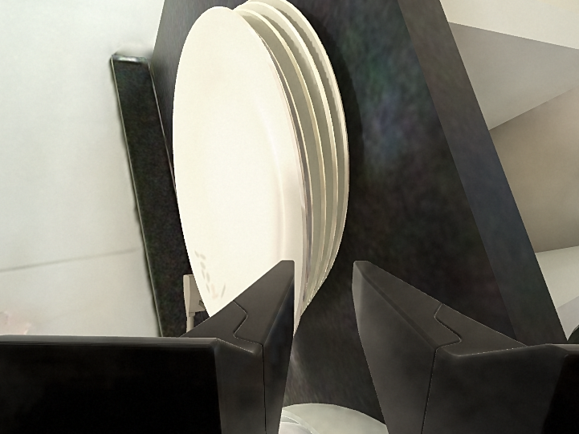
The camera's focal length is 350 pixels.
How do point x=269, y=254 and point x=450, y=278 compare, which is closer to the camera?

That would be point x=450, y=278.

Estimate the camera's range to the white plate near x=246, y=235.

Around 0.209 metres.

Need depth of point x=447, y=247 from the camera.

The depth is 0.141 metres.

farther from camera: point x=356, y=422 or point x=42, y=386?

It's point x=356, y=422.

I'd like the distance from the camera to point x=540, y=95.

Looks like 0.773 metres.

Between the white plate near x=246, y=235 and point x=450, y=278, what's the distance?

Just about 0.114 metres.

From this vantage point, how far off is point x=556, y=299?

Its depth is about 0.398 metres.

